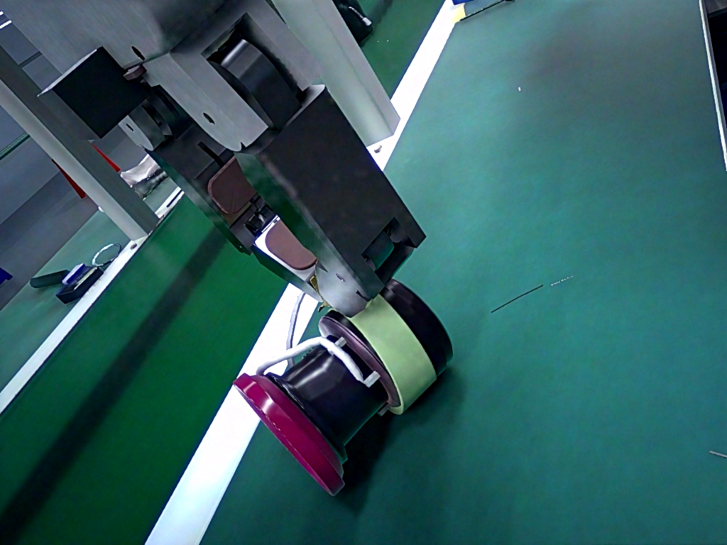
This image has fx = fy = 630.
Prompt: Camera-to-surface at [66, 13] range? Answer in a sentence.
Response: It's 216 mm away.

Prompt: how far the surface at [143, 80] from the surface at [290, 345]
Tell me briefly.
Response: Looks like 156 mm.

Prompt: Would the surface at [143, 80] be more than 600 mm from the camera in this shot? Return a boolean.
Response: false

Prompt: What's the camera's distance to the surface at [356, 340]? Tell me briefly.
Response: Around 307 mm.

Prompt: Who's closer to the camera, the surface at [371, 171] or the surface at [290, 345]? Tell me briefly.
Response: Looks like the surface at [371, 171].

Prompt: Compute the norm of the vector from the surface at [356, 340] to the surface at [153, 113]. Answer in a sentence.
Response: It comes to 145 mm.

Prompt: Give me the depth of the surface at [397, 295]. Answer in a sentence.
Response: The depth is 318 mm.

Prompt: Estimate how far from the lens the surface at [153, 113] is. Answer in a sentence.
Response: I'd estimate 297 mm.

